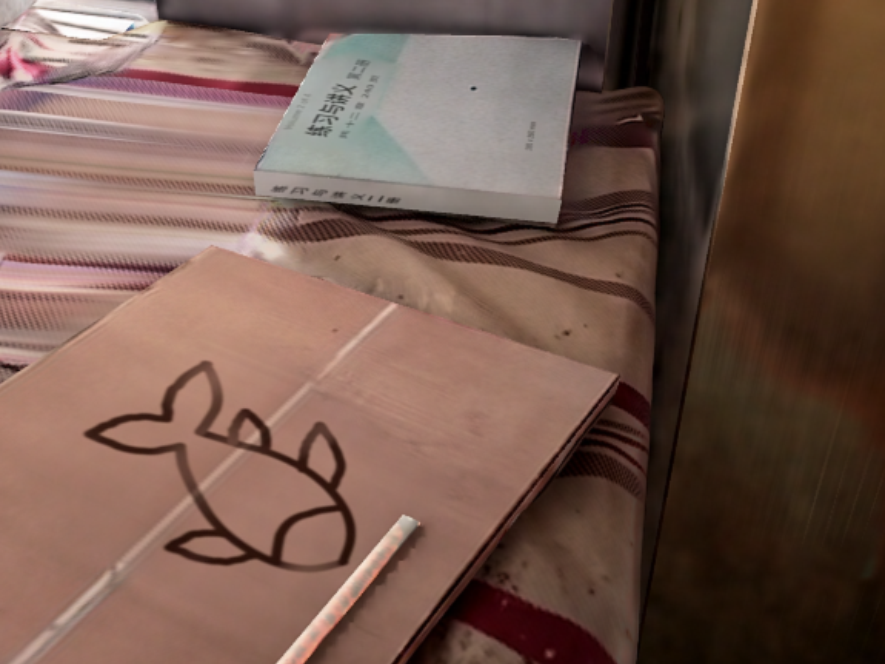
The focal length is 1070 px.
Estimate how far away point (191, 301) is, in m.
0.425
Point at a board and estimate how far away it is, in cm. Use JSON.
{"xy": [262, 387], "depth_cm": 38.3}
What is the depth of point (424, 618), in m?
0.304
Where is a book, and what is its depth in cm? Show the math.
Location: (397, 128)
Edges: (289, 105), (570, 131)
Size in the image = √((570 − 289)² + (131 − 105)²) = 282 px
Physical size ≈ 14.7 cm
Distance from the camera = focal length × physical size ÷ size in the image = 1070 × 14.7 ÷ 282 = 55.8 cm
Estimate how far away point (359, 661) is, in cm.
29.0
